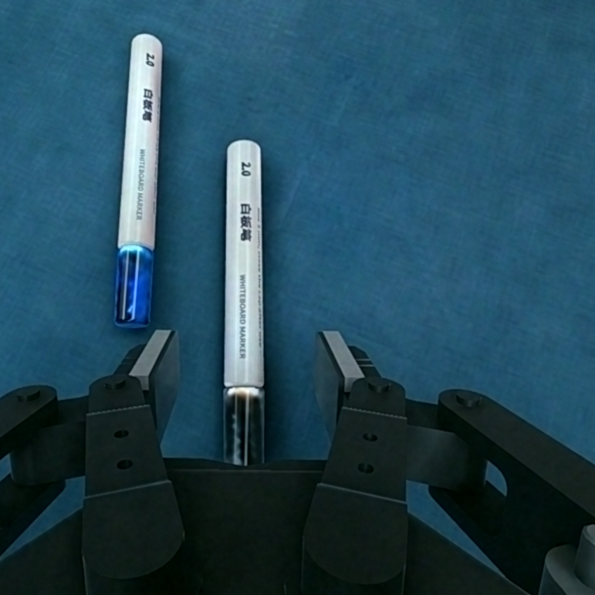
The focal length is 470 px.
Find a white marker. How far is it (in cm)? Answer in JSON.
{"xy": [240, 236], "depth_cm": 19.4}
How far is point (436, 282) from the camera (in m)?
0.20
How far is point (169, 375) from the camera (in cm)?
13.9
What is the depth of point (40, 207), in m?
0.22
